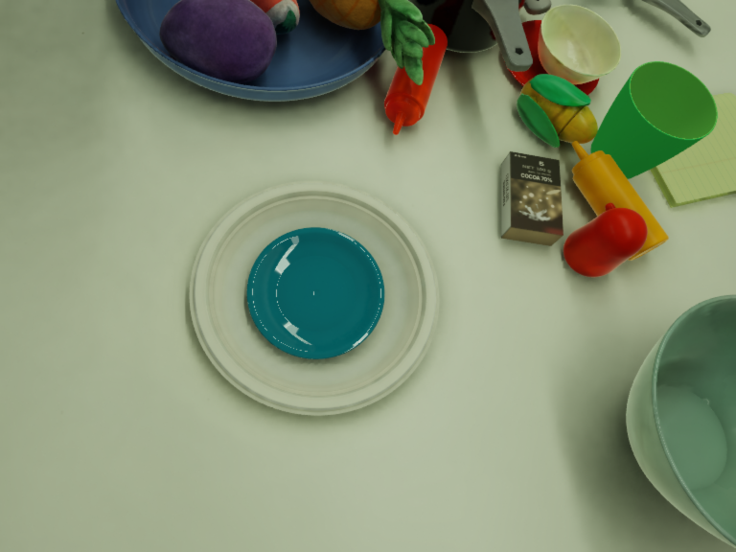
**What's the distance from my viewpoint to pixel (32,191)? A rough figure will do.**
40cm

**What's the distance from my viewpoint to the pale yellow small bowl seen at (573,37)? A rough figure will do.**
54cm

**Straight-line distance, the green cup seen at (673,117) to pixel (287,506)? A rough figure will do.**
45cm

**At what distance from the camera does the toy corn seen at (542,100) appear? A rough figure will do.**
48cm

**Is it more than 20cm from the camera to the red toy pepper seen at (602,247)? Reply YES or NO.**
YES

